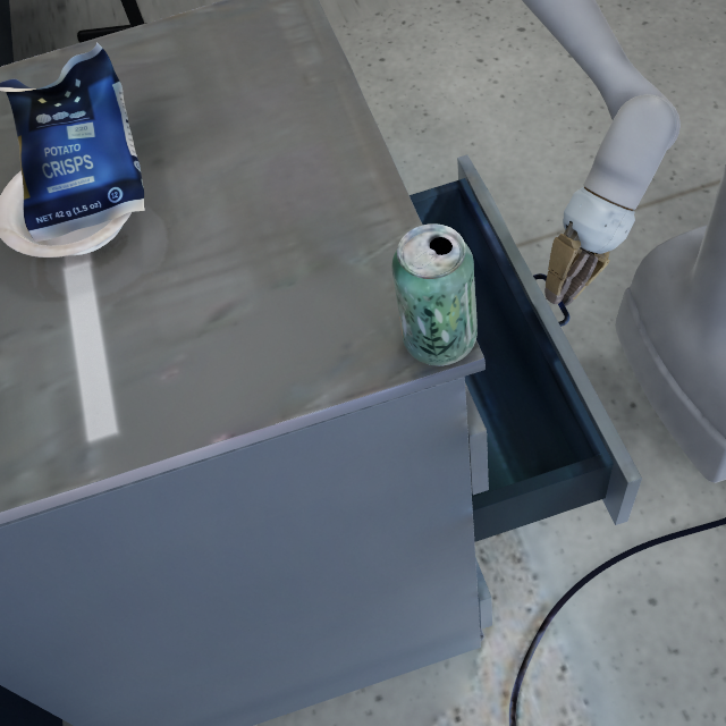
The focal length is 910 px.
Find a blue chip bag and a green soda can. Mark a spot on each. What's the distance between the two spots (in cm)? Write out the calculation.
Blue chip bag: pixel (89, 112), depth ≈ 89.0 cm
Green soda can: pixel (442, 328), depth ≈ 74.7 cm
Offset across the image ≈ 39.8 cm
Depth offset = 89.0 − 74.7 = 14.3 cm
Straight-line distance = √(offset across the image² + depth offset²) = √(39.8² + 14.3²) = 42.3 cm
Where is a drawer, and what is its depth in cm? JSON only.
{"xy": [480, 452], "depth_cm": 94.2}
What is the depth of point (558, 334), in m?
1.262
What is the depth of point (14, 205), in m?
0.926
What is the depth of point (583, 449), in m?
1.214
